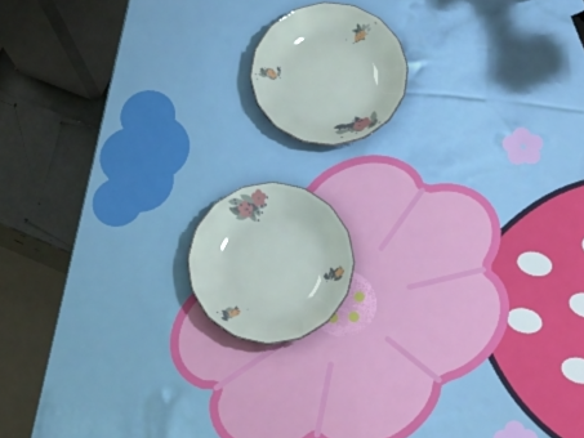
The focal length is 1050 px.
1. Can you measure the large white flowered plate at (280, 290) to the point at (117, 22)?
63.2 centimeters
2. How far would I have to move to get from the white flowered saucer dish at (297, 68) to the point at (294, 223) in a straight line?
12.1 centimeters
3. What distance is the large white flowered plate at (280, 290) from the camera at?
73.9 centimeters
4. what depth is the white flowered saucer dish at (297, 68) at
78.7 centimeters
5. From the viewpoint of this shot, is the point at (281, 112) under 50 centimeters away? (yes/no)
no
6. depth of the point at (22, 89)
131.0 centimeters
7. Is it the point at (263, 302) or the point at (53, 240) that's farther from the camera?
the point at (53, 240)
